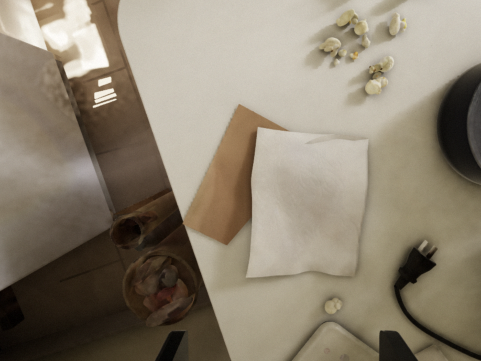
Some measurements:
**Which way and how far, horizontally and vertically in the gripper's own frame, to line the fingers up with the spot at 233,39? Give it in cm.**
The in-plane displacement from the gripper axis to the spot at 233,39 amounts to 5 centimeters left and 21 centimeters up.

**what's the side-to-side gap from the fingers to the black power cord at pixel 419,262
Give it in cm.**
Approximately 17 centimeters right.

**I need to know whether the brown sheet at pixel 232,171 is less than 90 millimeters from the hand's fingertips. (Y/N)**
N

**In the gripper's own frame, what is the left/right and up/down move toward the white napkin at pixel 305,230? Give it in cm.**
It's 4 centimeters right and 2 centimeters down in the gripper's frame.

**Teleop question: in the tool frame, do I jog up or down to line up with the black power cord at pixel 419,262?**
In the tool frame, the vertical direction toward the black power cord at pixel 419,262 is down.

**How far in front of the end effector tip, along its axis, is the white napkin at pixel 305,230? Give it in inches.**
Roughly 7 inches.

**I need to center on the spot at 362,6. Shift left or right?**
It's right for the spot at 362,6.

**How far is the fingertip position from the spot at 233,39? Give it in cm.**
Roughly 29 centimeters.

